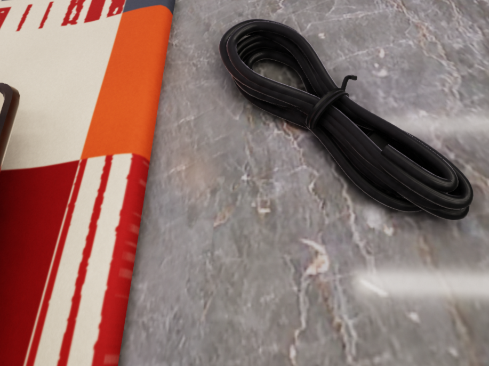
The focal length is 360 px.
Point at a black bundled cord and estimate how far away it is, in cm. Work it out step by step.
Pixel: (343, 127)
Endpoints: (228, 29), (465, 217)
Size in the image = sqrt((465 - 228)**2 + (217 - 29)**2) = 303 px
Actual size ~ 11.2 cm
Depth = focal length * actual size / size in the image = 360 * 11.2 / 303 = 13.3 cm
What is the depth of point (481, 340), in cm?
10.1
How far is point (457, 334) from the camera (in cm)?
10.3
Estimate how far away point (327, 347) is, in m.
0.105
